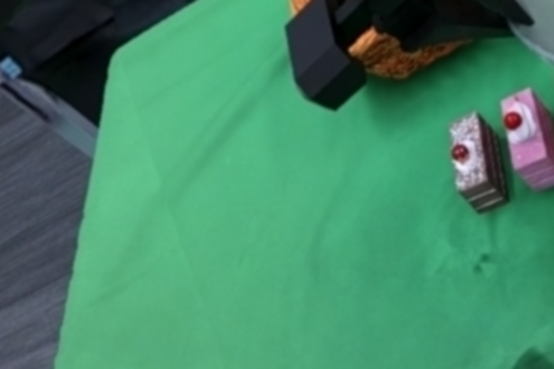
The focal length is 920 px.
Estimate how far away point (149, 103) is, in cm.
100.1
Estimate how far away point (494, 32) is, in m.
0.50
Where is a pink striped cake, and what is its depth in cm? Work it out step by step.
Location: (524, 111)
Edges: (519, 92), (545, 188)
Apparent size = √((545 − 519)² + (188 − 92)²) = 99 px
True size ≈ 6.9 cm
Depth = focal length × true size / apparent size = 920 × 6.9 / 99 = 64.1 cm
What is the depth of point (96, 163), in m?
0.99
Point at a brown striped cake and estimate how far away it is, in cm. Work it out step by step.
Location: (483, 156)
Edges: (470, 113), (486, 213)
Apparent size = √((486 − 470)² + (213 − 113)²) = 101 px
True size ≈ 7.1 cm
Depth = focal length × true size / apparent size = 920 × 7.1 / 101 = 64.7 cm
